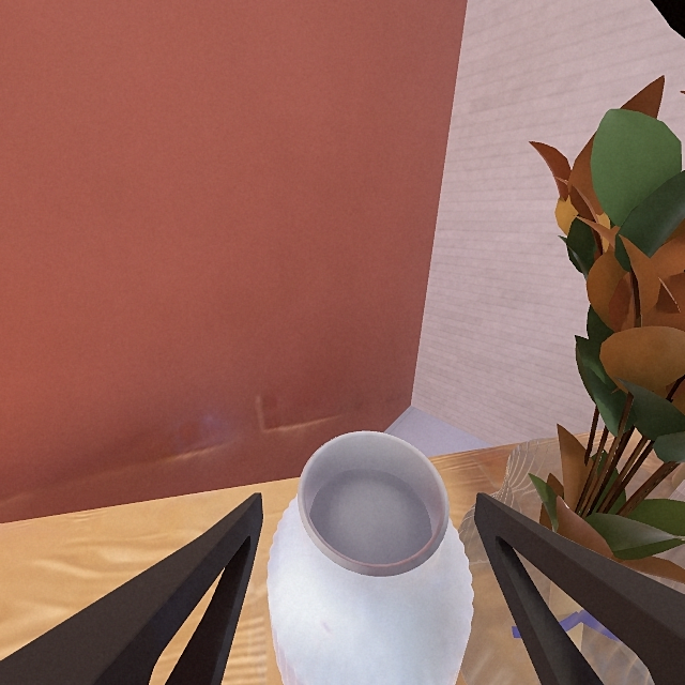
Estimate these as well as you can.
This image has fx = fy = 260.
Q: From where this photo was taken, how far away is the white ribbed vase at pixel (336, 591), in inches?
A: 3.5 inches
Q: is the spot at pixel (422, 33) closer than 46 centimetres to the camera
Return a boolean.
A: False
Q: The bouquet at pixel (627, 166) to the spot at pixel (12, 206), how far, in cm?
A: 57.1 centimetres
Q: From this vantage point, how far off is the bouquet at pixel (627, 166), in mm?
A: 95 millimetres
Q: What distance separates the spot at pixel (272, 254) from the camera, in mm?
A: 612 millimetres
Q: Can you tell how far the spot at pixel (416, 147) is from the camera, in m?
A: 0.904 metres
